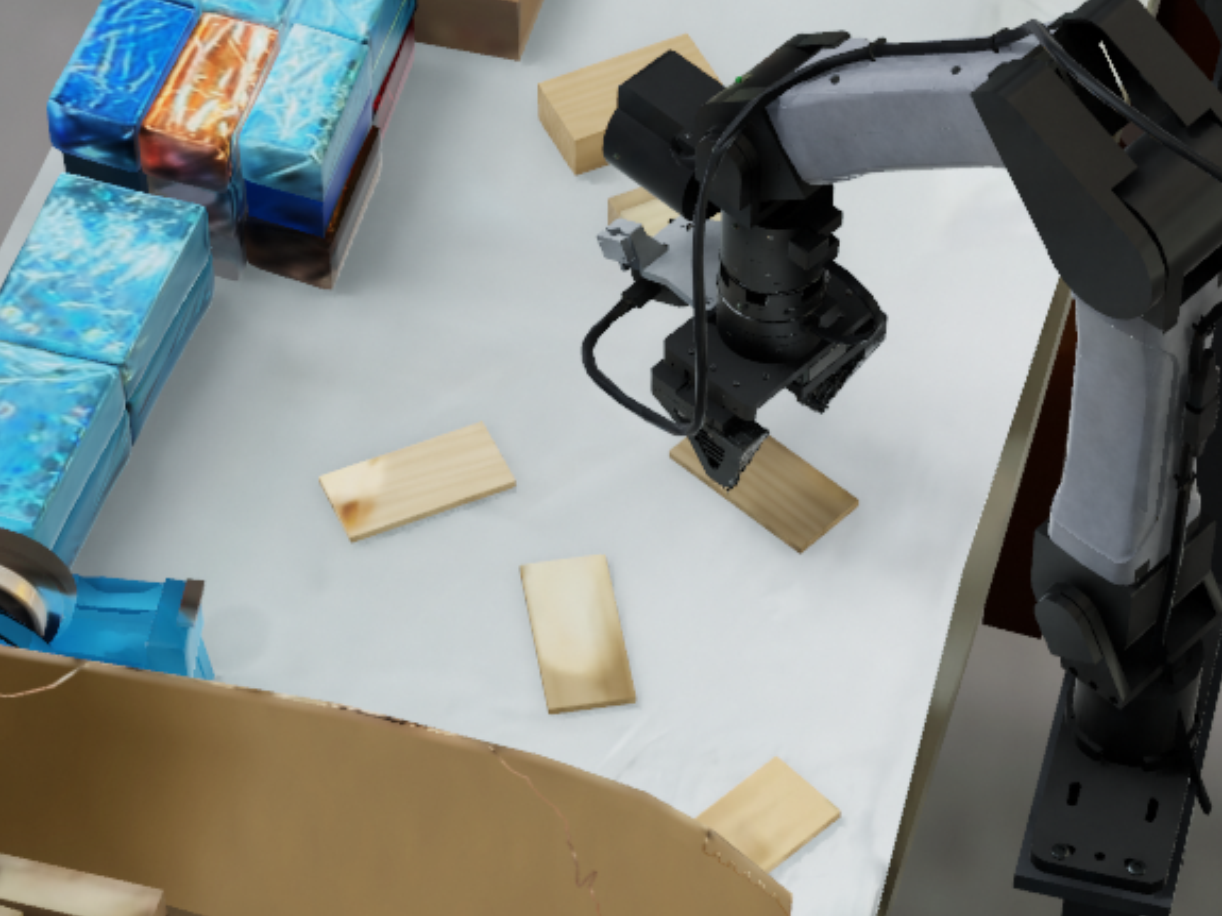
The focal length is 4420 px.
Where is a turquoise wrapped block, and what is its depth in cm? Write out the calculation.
Position in the image: (115, 239)
Endpoints: (27, 237), (176, 314)
Apparent span = √((176 - 27)² + (314 - 237)²) = 168 px
True span ≈ 9.3 cm
Depth = focal length · true span / apparent span = 4420 · 9.3 / 168 = 244.7 cm
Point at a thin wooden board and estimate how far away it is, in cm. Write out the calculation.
Position in the image: (598, 657)
Endpoints: (533, 642), (620, 625)
Apparent span = √((620 - 533)² + (642 - 625)²) = 89 px
True span ≈ 4.8 cm
Depth = focal length · true span / apparent span = 4420 · 4.8 / 89 = 238.4 cm
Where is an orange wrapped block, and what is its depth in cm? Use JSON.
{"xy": [192, 130], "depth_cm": 245.9}
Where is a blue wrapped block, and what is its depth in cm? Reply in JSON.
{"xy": [128, 66], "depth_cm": 249.2}
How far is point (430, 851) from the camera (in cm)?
215.6
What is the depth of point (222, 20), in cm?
251.5
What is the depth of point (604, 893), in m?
2.13
